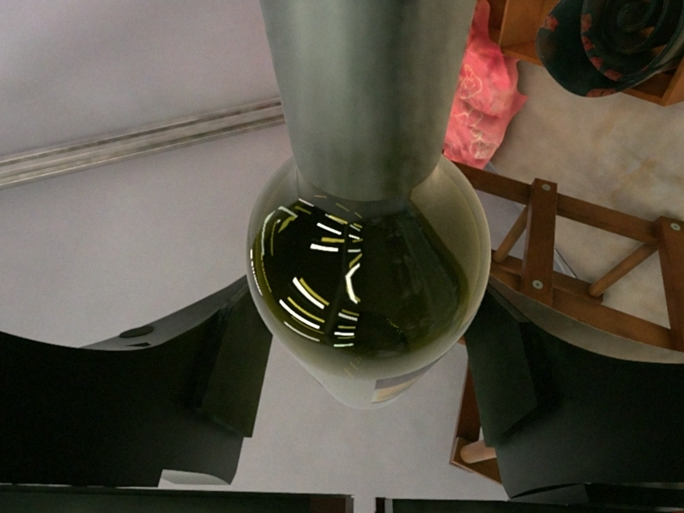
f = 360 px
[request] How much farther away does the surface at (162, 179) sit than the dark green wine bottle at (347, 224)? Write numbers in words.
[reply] four hundred forty-nine millimetres
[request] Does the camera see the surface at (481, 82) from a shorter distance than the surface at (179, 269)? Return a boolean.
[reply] true
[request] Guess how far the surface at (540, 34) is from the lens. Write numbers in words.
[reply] two hundred seventy millimetres
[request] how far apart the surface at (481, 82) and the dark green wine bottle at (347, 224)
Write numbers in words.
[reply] three hundred seventy-four millimetres
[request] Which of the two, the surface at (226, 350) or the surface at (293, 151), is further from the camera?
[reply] the surface at (226, 350)
